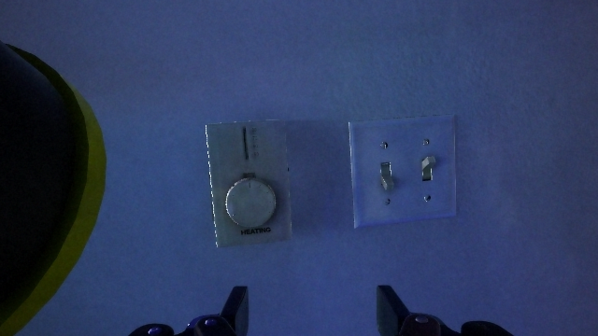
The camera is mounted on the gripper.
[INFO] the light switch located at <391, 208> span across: 11.4cm
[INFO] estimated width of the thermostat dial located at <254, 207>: 4.3cm
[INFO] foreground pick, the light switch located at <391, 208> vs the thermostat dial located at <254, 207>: the thermostat dial
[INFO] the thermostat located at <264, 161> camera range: 30.6cm
